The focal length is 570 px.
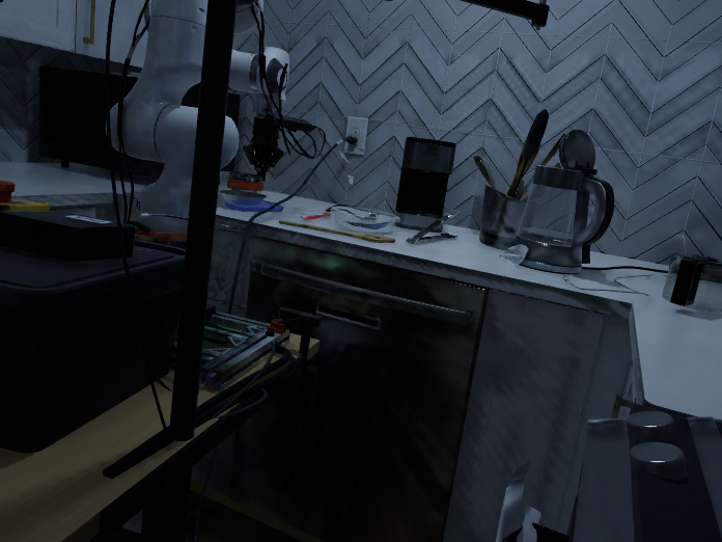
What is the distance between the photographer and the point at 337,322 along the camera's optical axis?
1363 millimetres

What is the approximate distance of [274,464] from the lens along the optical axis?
4.957 ft

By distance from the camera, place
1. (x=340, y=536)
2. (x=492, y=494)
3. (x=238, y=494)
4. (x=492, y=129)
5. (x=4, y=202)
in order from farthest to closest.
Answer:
(x=492, y=129) > (x=238, y=494) > (x=340, y=536) > (x=492, y=494) > (x=4, y=202)

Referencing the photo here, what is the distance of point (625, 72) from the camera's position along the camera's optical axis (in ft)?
5.14

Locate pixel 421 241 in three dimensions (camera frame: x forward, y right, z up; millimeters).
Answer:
(1450, 156, 76)

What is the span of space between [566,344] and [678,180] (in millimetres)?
734

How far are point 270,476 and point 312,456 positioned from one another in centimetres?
15.7

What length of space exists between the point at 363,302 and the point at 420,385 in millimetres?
231

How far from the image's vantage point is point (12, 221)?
30.50 inches

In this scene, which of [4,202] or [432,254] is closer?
[4,202]

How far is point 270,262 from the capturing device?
4.651 feet

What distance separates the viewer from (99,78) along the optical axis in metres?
1.80

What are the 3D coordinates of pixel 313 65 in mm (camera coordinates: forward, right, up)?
(1959, -164, 712)

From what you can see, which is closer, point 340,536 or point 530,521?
point 530,521

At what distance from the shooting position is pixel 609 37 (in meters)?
1.57

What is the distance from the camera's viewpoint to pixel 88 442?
2.291 feet

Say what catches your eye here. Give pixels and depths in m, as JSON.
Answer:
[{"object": "black silver coffee maker", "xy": [416, 184], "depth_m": 1.705}, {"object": "coffee jar", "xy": [699, 289], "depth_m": 1.051}, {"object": "glass vessel", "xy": [559, 189], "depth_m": 1.235}]

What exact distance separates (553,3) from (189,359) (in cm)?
147.7
